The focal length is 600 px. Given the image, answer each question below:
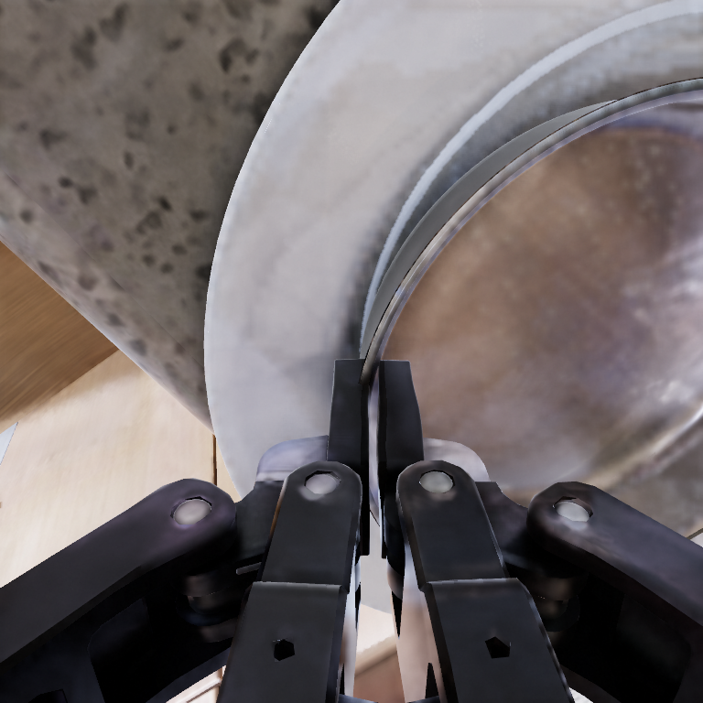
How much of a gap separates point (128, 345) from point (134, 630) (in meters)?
0.077

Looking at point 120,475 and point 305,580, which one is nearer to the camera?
point 305,580

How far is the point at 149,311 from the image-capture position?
13.9 centimetres

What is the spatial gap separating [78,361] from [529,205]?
109.9cm

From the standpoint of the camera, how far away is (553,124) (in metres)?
0.116

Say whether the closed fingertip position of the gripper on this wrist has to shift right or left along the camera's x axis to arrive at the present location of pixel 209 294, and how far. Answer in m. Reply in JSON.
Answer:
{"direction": "left", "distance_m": 0.032}

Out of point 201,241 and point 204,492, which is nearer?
point 204,492

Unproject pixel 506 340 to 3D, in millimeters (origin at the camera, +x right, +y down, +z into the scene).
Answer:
(40, -3, 154)

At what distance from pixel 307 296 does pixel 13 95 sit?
0.066 m

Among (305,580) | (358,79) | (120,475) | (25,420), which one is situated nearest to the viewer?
(305,580)

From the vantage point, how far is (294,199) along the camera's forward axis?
4.43 inches

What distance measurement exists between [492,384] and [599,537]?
3.28 inches

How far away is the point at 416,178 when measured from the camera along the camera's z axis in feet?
0.395

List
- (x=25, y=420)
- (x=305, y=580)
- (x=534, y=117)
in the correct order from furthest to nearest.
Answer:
(x=25, y=420) > (x=534, y=117) > (x=305, y=580)

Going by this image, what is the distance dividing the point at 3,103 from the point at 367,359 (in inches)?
3.28

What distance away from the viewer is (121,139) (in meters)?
0.119

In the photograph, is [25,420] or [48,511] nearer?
[48,511]

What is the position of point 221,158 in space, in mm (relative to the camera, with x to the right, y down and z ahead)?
(-27, -40, 125)

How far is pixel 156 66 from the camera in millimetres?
113

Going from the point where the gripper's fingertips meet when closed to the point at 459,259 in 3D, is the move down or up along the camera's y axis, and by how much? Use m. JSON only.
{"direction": "up", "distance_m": 0.033}

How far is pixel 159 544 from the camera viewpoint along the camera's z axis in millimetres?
78

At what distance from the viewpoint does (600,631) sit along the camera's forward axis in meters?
0.092

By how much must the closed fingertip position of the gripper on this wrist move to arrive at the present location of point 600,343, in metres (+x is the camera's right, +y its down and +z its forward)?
(0.064, -0.013, 0.028)

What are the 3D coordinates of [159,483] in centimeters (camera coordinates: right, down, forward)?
(-19.9, 13.7, 61.8)

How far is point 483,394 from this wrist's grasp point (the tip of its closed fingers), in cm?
4.2

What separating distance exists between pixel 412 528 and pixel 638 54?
0.361ft

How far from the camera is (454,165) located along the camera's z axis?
12.8cm
